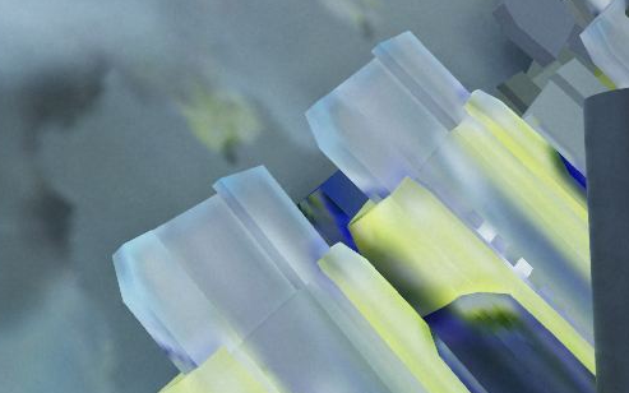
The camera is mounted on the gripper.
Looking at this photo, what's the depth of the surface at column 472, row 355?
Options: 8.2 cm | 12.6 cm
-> 12.6 cm
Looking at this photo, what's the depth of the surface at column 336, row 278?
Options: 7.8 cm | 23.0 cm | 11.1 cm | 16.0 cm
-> 11.1 cm
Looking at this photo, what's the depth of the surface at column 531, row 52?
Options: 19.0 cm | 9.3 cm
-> 19.0 cm
